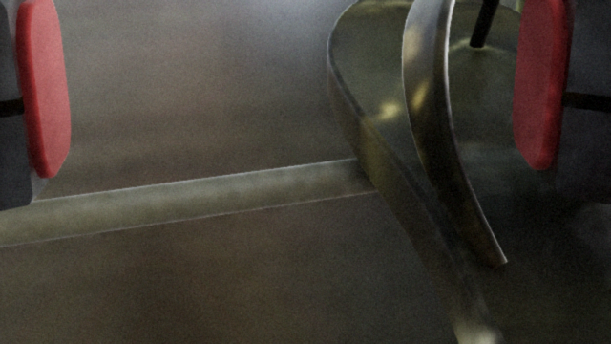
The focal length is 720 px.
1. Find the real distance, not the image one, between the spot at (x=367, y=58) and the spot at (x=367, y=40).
0.7 inches
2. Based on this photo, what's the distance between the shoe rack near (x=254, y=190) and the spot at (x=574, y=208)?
3.6 inches
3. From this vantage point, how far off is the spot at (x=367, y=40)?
10.9 inches
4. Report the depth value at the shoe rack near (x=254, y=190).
8.6 inches
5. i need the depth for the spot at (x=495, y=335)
5.2 inches
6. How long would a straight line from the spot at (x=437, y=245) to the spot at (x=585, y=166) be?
1.6 inches
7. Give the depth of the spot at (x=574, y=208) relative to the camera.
6.7 inches
